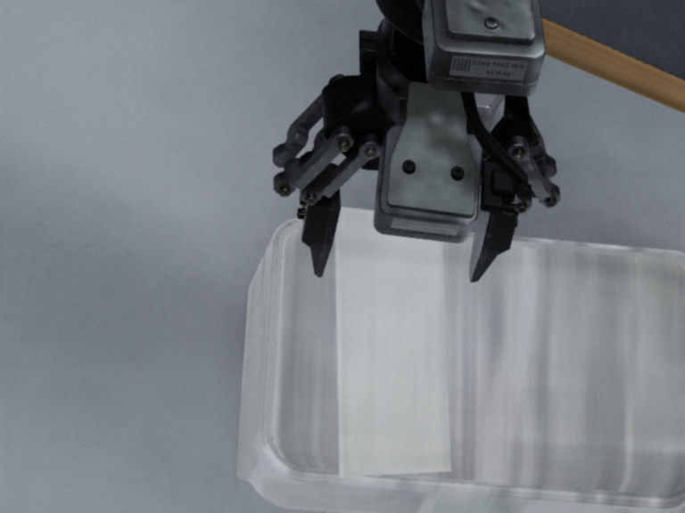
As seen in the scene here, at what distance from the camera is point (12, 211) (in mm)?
1065

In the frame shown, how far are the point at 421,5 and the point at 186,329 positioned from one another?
33.0 centimetres

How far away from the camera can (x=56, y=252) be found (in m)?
1.061

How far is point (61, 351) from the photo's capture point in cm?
104.3

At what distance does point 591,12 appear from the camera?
1.573m

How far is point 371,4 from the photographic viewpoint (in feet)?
3.716

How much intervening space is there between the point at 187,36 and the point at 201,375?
19.6 cm

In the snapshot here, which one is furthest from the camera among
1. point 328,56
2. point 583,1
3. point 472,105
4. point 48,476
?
point 583,1

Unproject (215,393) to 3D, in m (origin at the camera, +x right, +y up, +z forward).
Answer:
(-0.066, -0.071, 1.046)

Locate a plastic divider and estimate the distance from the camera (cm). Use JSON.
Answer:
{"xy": [373, 313], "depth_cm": 97.0}

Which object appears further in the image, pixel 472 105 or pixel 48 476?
pixel 48 476

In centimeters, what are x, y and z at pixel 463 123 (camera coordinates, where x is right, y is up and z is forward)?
(5.0, 5.5, 82.5)

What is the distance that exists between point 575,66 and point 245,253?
0.757 ft

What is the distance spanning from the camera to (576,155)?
1118 millimetres

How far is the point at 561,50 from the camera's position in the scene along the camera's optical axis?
115.9 centimetres

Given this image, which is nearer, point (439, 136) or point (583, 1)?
point (439, 136)

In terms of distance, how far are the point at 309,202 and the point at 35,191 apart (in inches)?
8.83

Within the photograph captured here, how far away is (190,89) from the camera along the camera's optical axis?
3.614 ft
